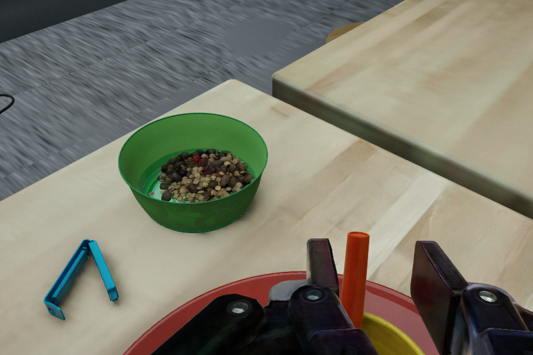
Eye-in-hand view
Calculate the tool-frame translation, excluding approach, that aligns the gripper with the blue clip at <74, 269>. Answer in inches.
Left 7.2in / down 3.3in
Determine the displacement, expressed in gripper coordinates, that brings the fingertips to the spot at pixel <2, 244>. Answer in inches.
Left 9.8in / down 3.0in / forward 7.8in
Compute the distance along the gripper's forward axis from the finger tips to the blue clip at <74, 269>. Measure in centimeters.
16.7cm
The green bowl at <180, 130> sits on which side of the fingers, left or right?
Left
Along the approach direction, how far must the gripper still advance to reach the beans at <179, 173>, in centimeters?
26.6cm
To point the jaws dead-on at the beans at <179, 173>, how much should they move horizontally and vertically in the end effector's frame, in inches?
Left 4.9in / down 1.5in
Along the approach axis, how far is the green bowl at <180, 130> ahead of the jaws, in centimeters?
28.7cm
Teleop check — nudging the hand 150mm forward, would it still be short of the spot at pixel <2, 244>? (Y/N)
Y
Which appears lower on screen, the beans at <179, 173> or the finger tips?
The finger tips
